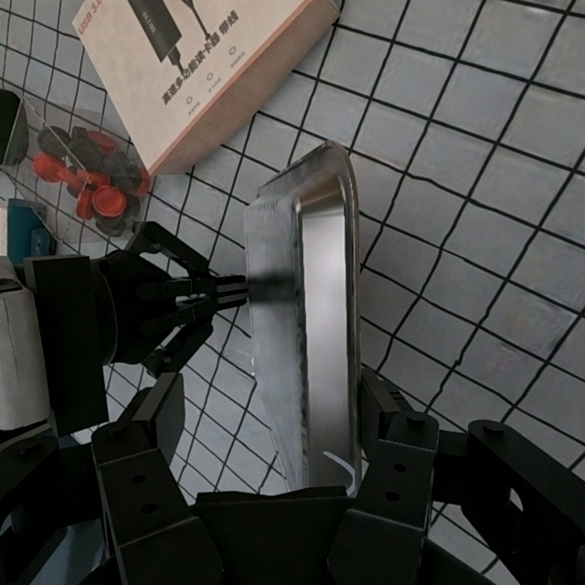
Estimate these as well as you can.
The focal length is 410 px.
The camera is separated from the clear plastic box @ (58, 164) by 14 inches.
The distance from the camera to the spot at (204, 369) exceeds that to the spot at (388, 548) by 15 inches.
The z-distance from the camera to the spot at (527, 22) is 10 inches.
